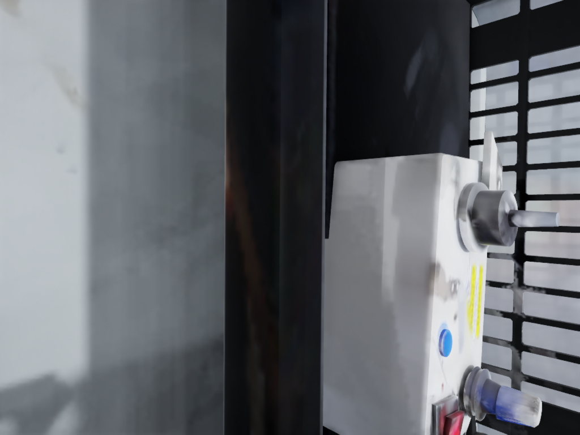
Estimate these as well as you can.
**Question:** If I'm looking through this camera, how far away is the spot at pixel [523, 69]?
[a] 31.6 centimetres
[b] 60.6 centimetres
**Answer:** a

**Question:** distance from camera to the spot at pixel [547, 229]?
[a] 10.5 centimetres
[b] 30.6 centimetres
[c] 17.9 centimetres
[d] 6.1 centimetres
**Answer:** b

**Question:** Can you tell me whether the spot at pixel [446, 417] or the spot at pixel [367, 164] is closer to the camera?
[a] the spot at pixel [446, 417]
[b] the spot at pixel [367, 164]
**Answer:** a

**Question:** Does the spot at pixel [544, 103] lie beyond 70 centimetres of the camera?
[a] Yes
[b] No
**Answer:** b

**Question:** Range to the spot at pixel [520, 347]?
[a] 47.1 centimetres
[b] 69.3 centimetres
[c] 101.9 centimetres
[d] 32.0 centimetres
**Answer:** d

